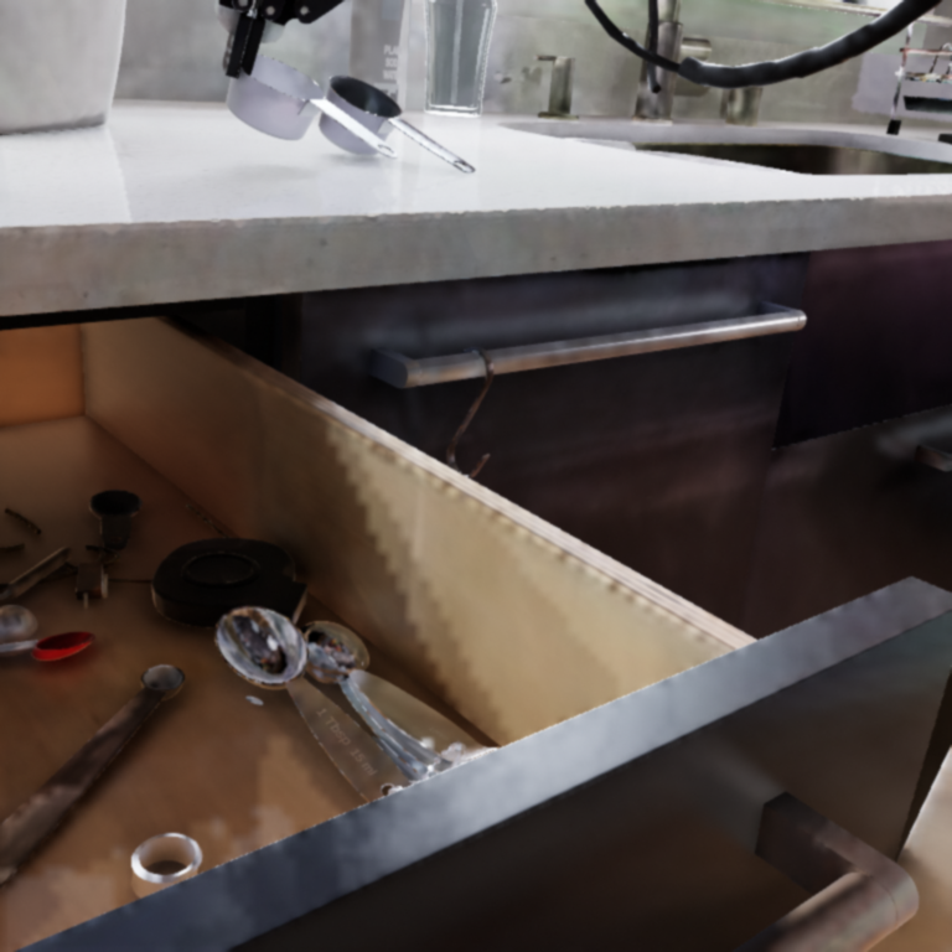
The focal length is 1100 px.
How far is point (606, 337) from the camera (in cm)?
63.9
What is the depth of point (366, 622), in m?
0.463
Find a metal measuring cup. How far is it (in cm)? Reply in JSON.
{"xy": [352, 92], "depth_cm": 76.5}
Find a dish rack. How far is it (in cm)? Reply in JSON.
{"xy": [894, 125], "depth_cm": 155.6}
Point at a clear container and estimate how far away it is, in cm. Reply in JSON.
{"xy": [454, 93], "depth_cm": 117.4}
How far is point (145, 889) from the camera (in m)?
0.318
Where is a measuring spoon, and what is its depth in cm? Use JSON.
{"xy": [93, 755], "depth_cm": 37.1}
